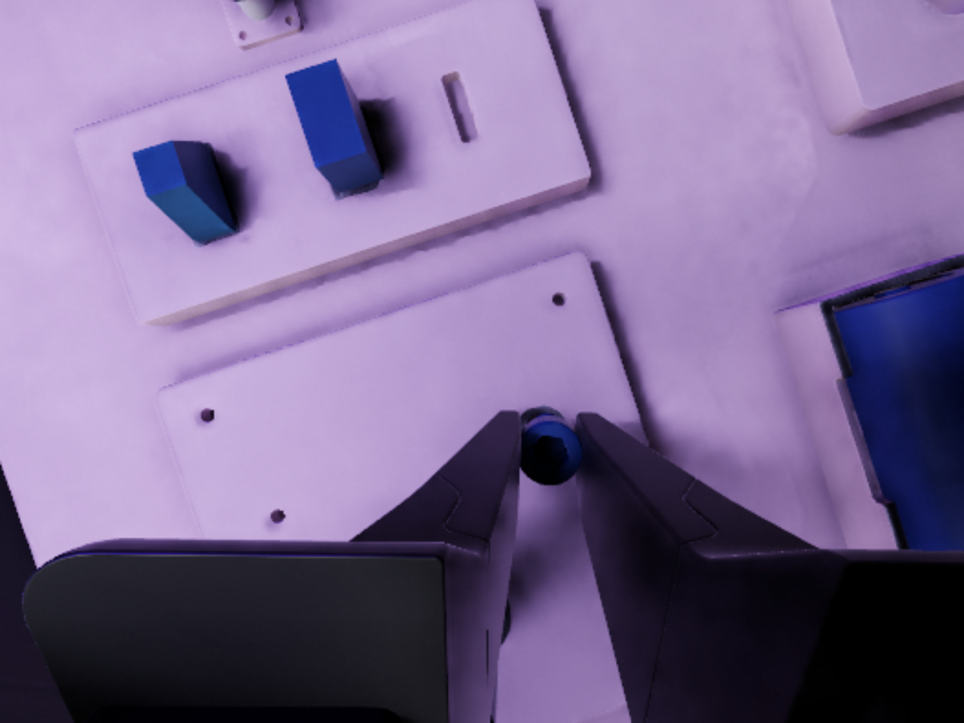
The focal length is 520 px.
Query: What's the grasp width for the blue small upright bar at (194,180)?
Result: 17 mm
Query: Roughly how far is the blue small upright bar at (194,180) from the blue fastener at (542,454) in the actual scene?
1: 997 mm
2: 457 mm
3: 209 mm
4: 96 mm
Result: 4: 96 mm
